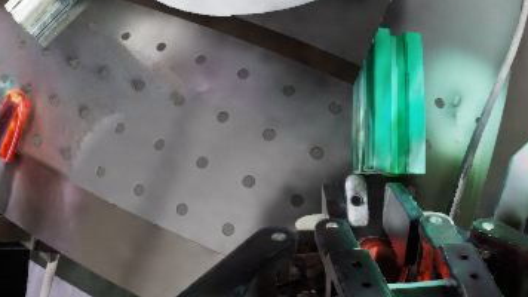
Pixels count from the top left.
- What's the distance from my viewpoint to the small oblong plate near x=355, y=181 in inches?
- 7.1 in
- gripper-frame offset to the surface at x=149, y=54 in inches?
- 4.4 in to the left, 2.6 in up, 2.1 in forward
